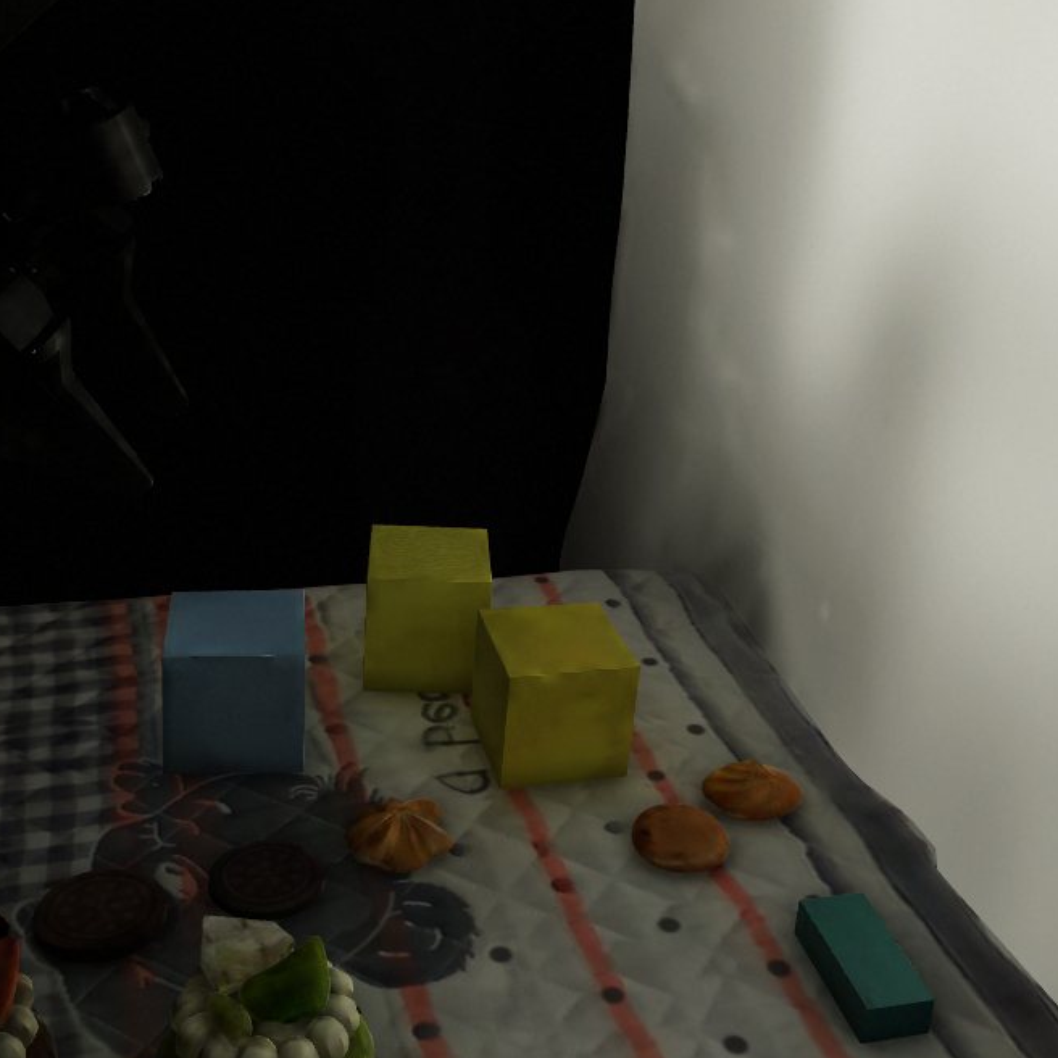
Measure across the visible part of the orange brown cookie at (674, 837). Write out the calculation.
True span ≈ 4.2 cm
Opposite edges: (630, 837), (728, 837)
Span in pixels = 728 − 630 = 98 px
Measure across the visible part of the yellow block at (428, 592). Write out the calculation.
True span ≈ 8.4 cm
Opposite edges: (424, 693), (431, 527)
Span in pixels = √((431 − 424)² + (693 − 527)²) = 166 px
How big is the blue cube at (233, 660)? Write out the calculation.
True span ≈ 8.2 cm
Opposite edges: (233, 590), (233, 772)
Span in pixels = 772 − 590 = 182 px
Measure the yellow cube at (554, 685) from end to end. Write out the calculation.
True span ≈ 8.2 cm
Opposite edges: (550, 605), (561, 783)
Span in pixels = √((561 − 550)² + (783 − 605)²) = 178 px
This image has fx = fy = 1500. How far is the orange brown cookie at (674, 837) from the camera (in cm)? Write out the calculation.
Depth = focal length × true span / span in pixels = 1500 × 4.2 / 98 = 64.3 cm
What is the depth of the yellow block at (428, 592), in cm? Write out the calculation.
Depth = focal length × true span / span in pixels = 1500 × 8.4 / 166 = 75.9 cm
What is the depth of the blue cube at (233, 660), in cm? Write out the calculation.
Depth = focal length × true span / span in pixels = 1500 × 8.2 / 182 = 67.6 cm
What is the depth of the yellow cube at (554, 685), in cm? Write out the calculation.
Depth = focal length × true span / span in pixels = 1500 × 8.2 / 178 = 69.1 cm
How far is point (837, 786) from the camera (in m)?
0.69
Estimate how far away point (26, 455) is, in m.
0.56
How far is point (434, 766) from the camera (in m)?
0.68
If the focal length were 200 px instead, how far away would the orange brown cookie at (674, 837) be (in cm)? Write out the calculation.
Depth = focal length × true span / span in pixels = 200 × 4.2 / 98 = 8.6 cm
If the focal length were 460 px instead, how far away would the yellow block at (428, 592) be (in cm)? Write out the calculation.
Depth = focal length × true span / span in pixels = 460 × 8.4 / 166 = 23.3 cm
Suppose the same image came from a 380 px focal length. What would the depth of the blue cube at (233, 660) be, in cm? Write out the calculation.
Depth = focal length × true span / span in pixels = 380 × 8.2 / 182 = 17.1 cm
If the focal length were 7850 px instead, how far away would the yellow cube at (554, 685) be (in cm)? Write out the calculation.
Depth = focal length × true span / span in pixels = 7850 × 8.2 / 178 = 361.6 cm
